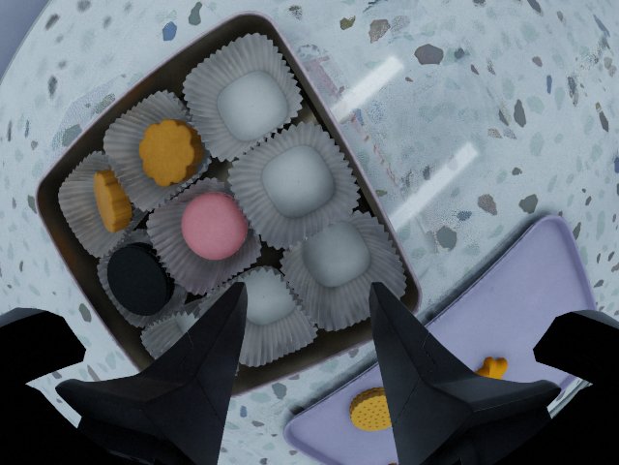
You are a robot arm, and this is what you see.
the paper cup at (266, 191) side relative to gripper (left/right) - left
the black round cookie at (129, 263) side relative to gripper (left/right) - left
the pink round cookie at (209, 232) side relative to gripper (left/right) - left
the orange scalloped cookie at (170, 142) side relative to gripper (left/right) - left
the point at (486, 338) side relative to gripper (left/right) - right
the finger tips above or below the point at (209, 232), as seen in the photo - below
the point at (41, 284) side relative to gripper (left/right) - left
